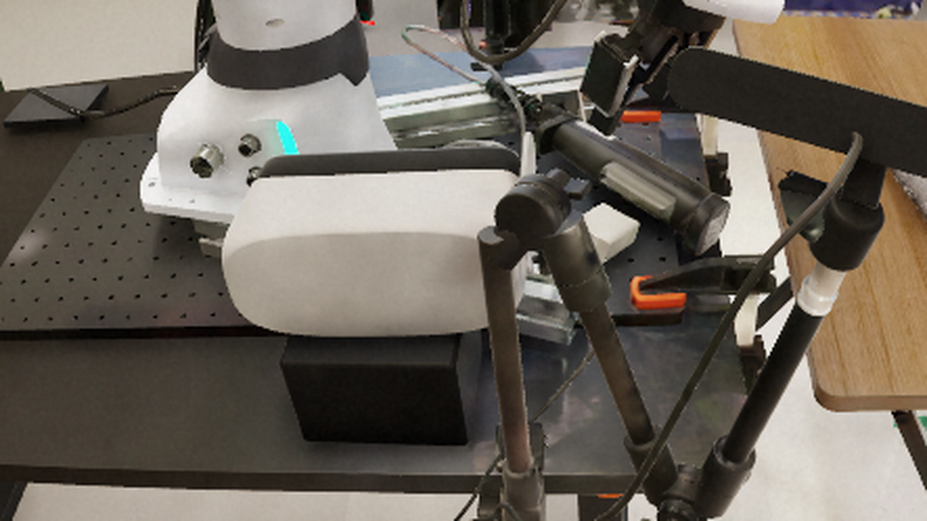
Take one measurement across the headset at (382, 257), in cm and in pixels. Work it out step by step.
Real span ≈ 11.8 cm
Edge pixels: (373, 151), (390, 336)
Span in pixels = √((390 - 373)² + (336 - 151)²) = 186 px
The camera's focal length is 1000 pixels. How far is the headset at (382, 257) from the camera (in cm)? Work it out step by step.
Distance from the camera = focal length × real span / span in pixels = 1000 × 11.8 / 186 = 63.4 cm
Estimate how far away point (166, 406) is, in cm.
69.5
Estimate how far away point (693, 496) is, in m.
0.533
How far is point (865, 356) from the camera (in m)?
0.707
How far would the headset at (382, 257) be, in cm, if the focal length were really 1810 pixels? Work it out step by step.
Distance from the camera = focal length × real span / span in pixels = 1810 × 11.8 / 186 = 114.8 cm
